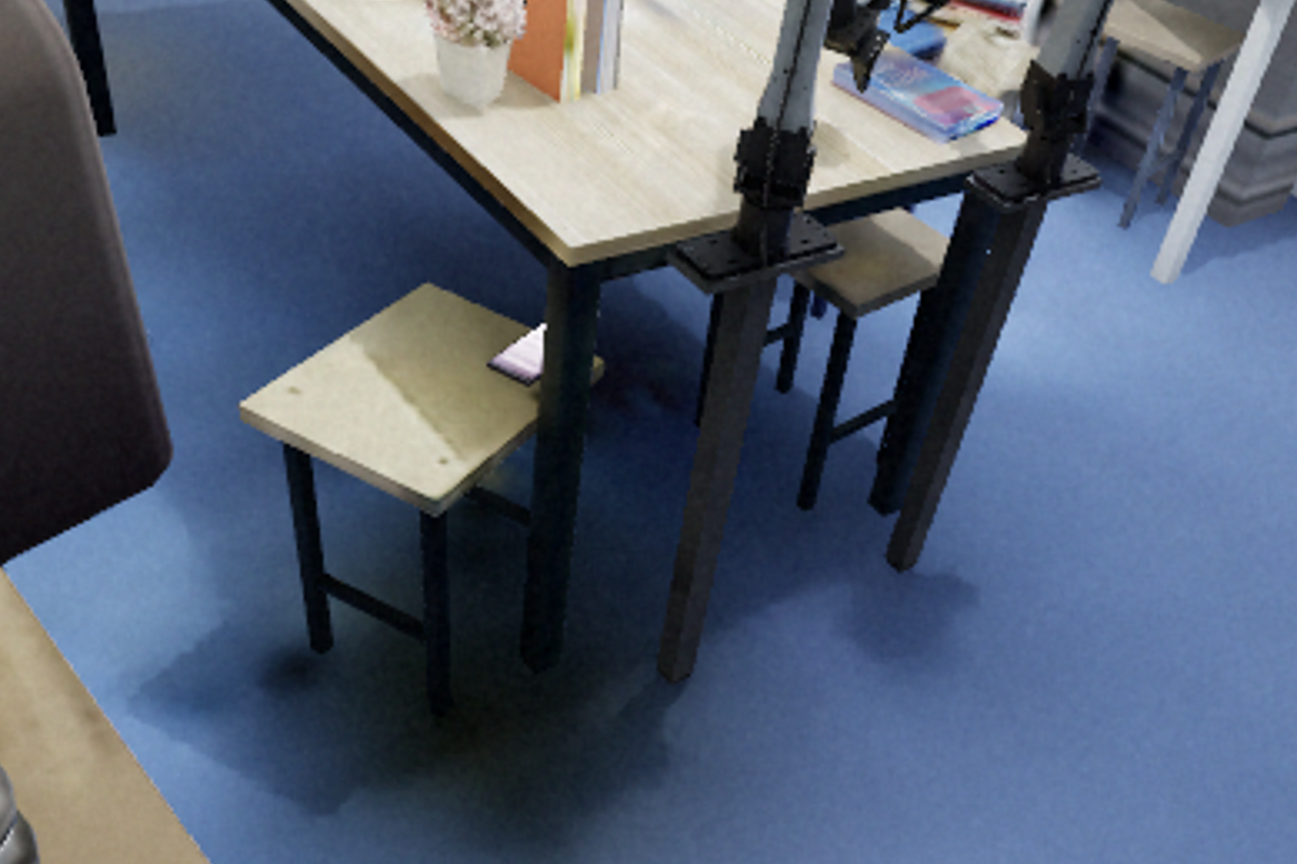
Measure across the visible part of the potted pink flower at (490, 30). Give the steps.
True size: about 11.2 cm
Edge pixels: (434, 30), (522, 30)
Size in the image = 522 - 434 = 88 px
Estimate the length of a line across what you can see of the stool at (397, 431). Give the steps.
True size: about 55.0 cm
Edge pixels: (310, 637), (456, 293)
Size in the image = sqrt((456 - 310)^2 + (637 - 293)^2) = 374 px
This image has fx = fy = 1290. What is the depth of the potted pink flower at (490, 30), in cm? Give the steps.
Distance from the camera = focal length * true size / size in the image = 1290 * 11.2 / 88 = 164.2 cm
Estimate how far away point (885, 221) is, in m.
2.225
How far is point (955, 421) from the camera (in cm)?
205.9
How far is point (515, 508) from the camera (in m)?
2.015
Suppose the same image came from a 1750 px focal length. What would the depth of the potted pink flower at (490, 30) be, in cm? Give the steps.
Distance from the camera = focal length * true size / size in the image = 1750 * 11.2 / 88 = 222.7 cm
